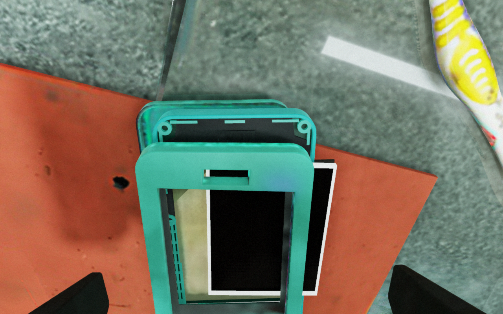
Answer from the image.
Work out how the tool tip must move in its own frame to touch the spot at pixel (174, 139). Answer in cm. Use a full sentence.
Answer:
Move the gripper 2.2 cm left, 4.4 cm up and 1.4 cm forward.
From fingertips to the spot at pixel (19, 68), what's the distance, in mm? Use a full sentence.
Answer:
The distance from the fingertips to the spot at pixel (19, 68) is 101 mm.
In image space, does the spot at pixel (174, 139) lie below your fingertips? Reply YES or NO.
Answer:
NO.
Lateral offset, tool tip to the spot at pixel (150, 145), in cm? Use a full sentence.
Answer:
Lining my fingers up with the spot at pixel (150, 145) takes a sideways move of 2.8 cm left.
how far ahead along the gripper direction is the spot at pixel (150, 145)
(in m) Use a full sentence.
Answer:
The approach depth from the fingertips to the spot at pixel (150, 145) is about 0.009 m.
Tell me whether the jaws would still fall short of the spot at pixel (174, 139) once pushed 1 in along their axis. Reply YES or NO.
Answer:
NO
